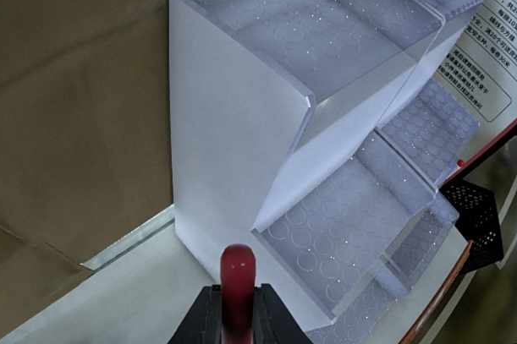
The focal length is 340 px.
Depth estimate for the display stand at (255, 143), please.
The display stand at (255, 143) has a depth from the camera of 15.2 cm.

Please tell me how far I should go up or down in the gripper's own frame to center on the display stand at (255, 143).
The up/down move of the end effector in its own frame that lines it up with the display stand at (255, 143) is 2.1 cm up.

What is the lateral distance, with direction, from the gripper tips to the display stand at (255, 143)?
For the fingers to line up with the display stand at (255, 143), the hand should shift 0.9 cm right.

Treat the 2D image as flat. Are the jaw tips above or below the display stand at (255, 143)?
In the 2D image, the jaw tips are below the display stand at (255, 143).

